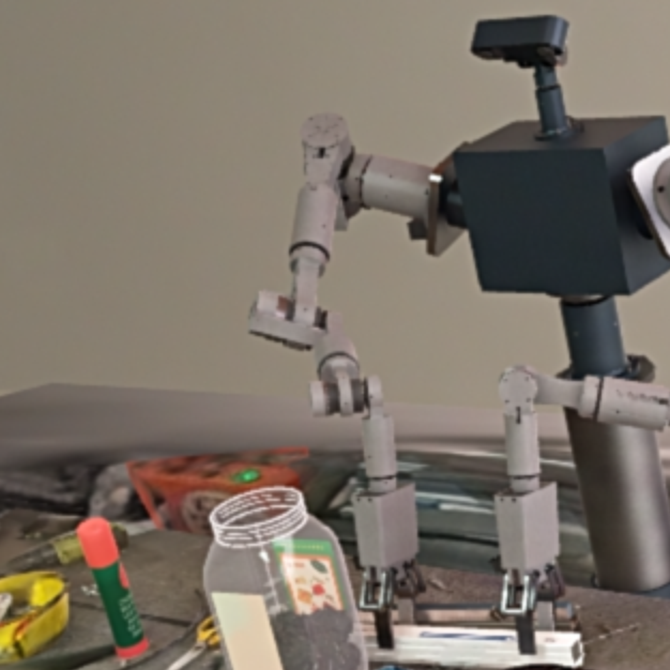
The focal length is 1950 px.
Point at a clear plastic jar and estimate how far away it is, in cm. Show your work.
Pixel: (281, 628)
Opposite edges: (214, 624), (350, 590)
Size in pixels = sqrt((350 - 214)**2 + (624 - 590)**2) = 140 px
Physical size ~ 17.8 cm
Distance from the camera = focal length * physical size / size in pixels = 1950 * 17.8 / 140 = 247.9 cm
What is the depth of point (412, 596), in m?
2.614
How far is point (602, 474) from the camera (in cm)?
297.5
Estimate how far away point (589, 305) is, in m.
2.960
